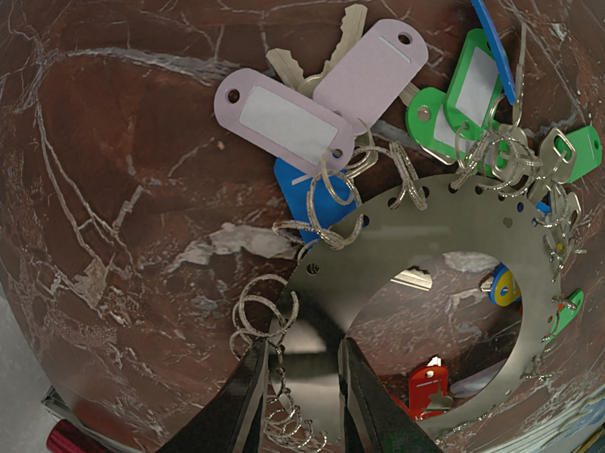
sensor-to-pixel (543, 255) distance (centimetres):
8.3
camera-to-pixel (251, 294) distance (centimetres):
10.4
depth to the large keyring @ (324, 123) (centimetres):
7.8
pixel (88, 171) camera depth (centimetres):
8.9
